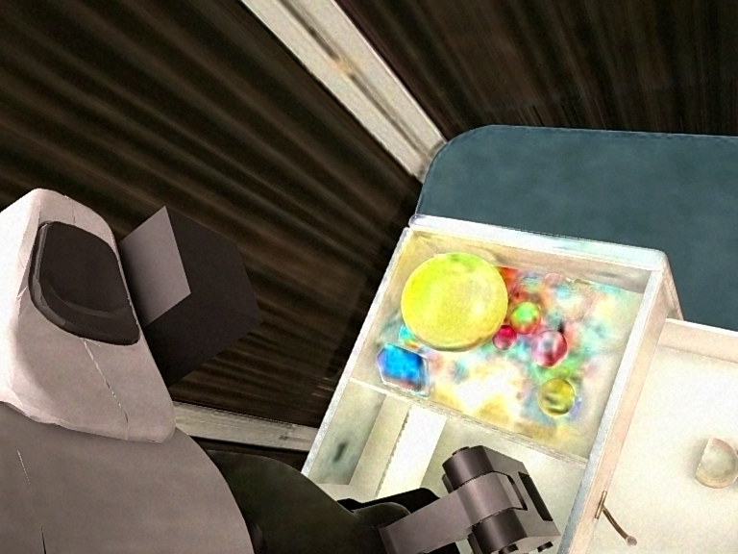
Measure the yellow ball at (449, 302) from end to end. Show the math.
Real size ≈ 4.7 cm
Opposite edges: (401, 302), (507, 302)
Apparent size = 507 - 401 = 106 px
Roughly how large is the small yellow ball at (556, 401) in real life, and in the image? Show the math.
Real size ≈ 1.7 cm
Opposite edges: (556, 378), (556, 416)
Apparent size = 416 - 378 = 38 px
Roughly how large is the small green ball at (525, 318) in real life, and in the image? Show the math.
Real size ≈ 1.5 cm
Opposite edges: (525, 302), (525, 334)
Apparent size = 334 - 302 = 32 px
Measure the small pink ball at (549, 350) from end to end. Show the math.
Real size ≈ 1.7 cm
Opposite edges: (549, 330), (549, 367)
Apparent size = 367 - 330 = 37 px
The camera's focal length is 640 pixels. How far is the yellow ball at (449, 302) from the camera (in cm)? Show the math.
Distance from the camera = focal length * real size / apparent size = 640 * 4.7 / 106 = 28.4 cm
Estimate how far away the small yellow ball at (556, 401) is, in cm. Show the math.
Distance from the camera = focal length * real size / apparent size = 640 * 1.7 / 38 = 28.6 cm
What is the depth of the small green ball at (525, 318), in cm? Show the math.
Distance from the camera = focal length * real size / apparent size = 640 * 1.5 / 32 = 30.0 cm
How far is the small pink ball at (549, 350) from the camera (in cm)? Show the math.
Distance from the camera = focal length * real size / apparent size = 640 * 1.7 / 37 = 29.4 cm
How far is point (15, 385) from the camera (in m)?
0.094
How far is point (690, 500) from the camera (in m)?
0.327
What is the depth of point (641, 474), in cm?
34.1
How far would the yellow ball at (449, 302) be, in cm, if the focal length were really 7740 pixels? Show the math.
Distance from the camera = focal length * real size / apparent size = 7740 * 4.7 / 106 = 343.2 cm
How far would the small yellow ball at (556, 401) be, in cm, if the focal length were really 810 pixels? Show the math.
Distance from the camera = focal length * real size / apparent size = 810 * 1.7 / 38 = 36.2 cm
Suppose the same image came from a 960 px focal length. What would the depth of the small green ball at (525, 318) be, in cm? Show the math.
Distance from the camera = focal length * real size / apparent size = 960 * 1.5 / 32 = 45.0 cm
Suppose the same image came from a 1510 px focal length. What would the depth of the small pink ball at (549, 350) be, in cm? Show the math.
Distance from the camera = focal length * real size / apparent size = 1510 * 1.7 / 37 = 69.4 cm
